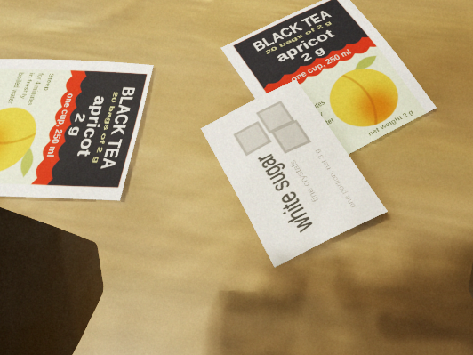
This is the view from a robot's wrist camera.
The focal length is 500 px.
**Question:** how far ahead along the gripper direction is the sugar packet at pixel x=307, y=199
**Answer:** 58 millimetres.

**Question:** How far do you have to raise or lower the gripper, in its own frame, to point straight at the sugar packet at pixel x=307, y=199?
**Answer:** Down: 19 millimetres.

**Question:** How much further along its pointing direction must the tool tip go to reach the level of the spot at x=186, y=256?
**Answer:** 49 millimetres.

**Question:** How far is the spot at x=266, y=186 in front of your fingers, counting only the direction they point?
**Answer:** 64 millimetres.

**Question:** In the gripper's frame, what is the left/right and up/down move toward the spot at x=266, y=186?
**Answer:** Left: 6 millimetres; down: 17 millimetres.

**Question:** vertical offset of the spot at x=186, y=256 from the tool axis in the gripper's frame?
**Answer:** Down: 34 millimetres.

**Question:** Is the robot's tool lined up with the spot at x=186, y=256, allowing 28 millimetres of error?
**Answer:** No.

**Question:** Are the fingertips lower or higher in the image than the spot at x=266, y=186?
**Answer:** Lower.

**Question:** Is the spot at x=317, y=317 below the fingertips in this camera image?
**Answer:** Yes.

